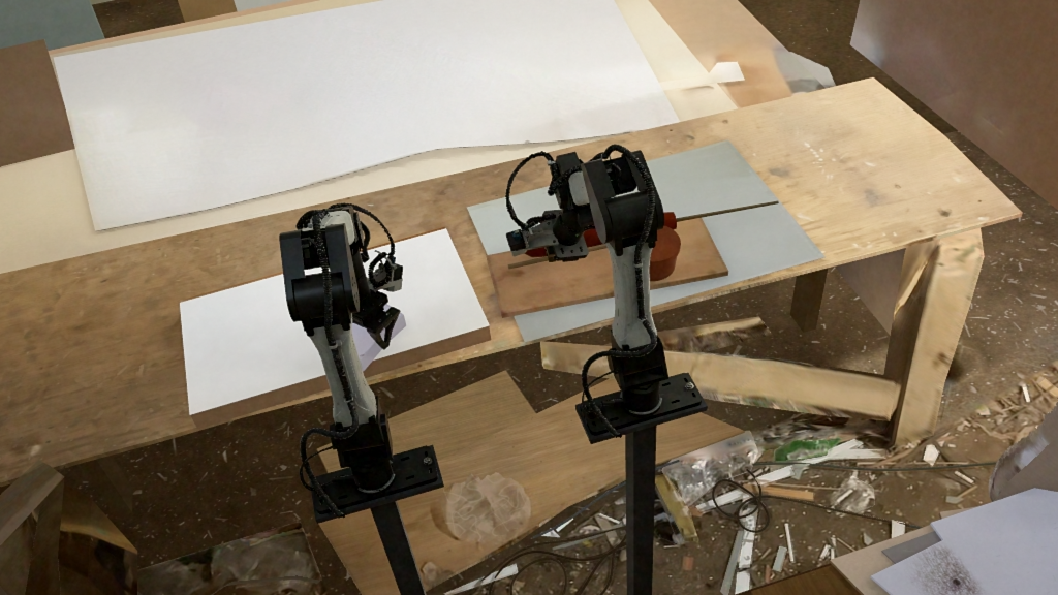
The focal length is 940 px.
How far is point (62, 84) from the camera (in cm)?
277.0
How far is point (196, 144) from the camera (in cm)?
248.6
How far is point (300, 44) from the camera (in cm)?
282.7
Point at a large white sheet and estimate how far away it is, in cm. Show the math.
Pixel: (177, 142)
Edges: (74, 144), (636, 40)
Size in pixels = √((636 - 74)² + (144 - 40)²) = 572 px
Physical size ≈ 157.2 cm
Distance = focal length · physical size / size in pixels = 940 · 157.2 / 572 = 258.3 cm
